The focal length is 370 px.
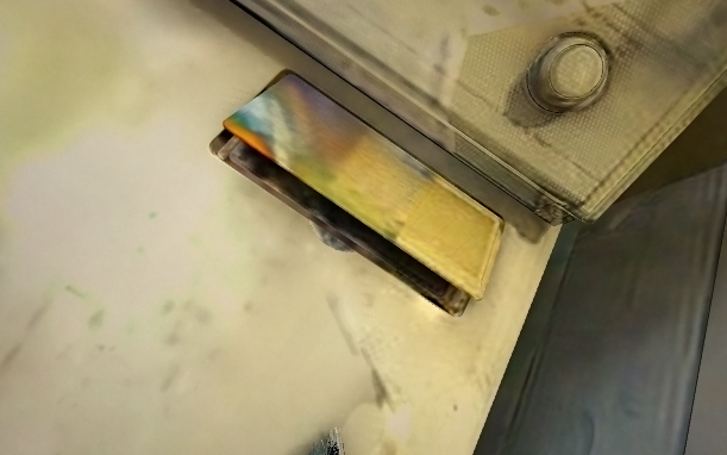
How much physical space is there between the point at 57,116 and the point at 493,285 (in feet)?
1.103

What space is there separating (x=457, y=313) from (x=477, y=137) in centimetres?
13.3

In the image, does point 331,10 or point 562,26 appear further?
point 331,10

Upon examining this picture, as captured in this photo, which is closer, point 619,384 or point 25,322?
point 25,322

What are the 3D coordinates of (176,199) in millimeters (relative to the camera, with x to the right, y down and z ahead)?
(-129, -20, 259)

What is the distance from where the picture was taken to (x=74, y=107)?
0.861 feet

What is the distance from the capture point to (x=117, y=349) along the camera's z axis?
0.227m

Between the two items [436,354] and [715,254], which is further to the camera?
[715,254]

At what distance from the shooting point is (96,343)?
0.742ft

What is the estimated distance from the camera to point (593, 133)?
0.244m

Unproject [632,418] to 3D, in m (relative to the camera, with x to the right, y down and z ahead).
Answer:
(0.200, 0.141, 0.270)

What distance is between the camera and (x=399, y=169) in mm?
285

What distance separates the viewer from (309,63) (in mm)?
308

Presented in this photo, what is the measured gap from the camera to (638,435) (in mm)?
259

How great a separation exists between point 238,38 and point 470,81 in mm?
193

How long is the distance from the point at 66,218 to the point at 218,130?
111mm

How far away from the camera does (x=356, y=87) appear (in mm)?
311
